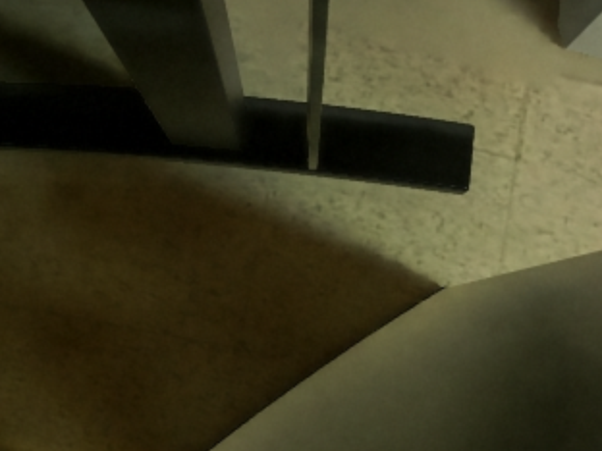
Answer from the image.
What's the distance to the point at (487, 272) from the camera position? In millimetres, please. I'd say 913 mm.
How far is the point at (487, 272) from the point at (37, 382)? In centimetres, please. I get 58.5 cm.
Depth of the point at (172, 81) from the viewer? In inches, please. Its depth is about 23.9 in.
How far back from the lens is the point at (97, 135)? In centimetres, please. It's about 82.2 cm away.
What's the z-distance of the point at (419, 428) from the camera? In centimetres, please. The point at (419, 428) sits about 28.4 cm away.
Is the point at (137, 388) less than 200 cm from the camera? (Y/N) Y
